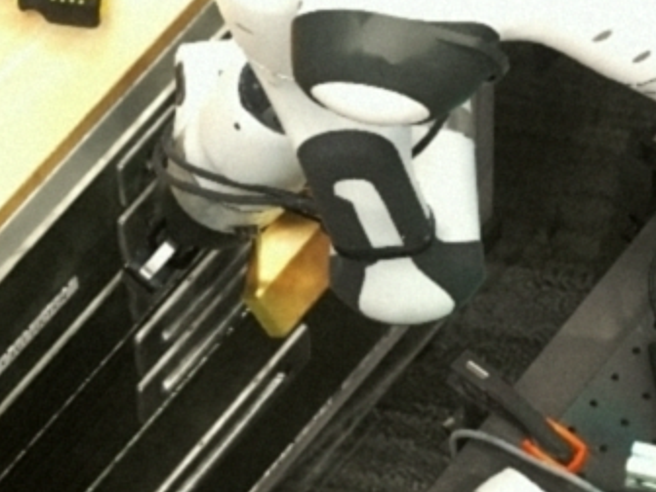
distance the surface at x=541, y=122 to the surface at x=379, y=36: 5.2 feet
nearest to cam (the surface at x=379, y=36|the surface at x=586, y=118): the surface at x=379, y=36
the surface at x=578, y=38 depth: 8.5 feet
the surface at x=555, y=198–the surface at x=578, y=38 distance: 5.0 feet
